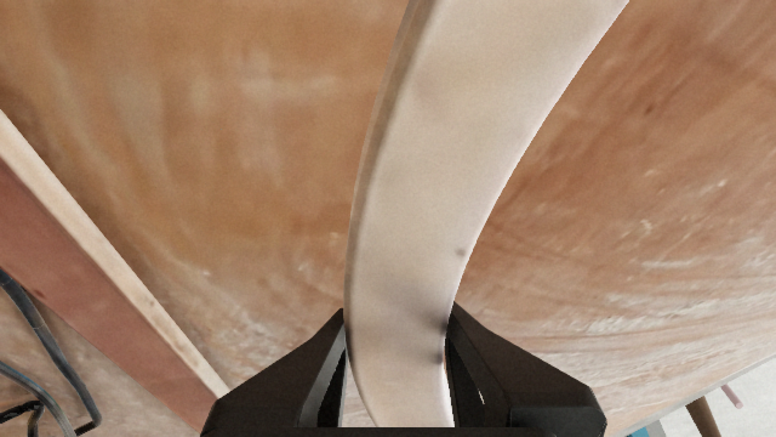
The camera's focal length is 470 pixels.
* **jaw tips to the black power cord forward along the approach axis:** 13.9 cm
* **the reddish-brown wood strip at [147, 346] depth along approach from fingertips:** 10.5 cm
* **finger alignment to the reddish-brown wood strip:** left 16.2 cm, then down 10.6 cm
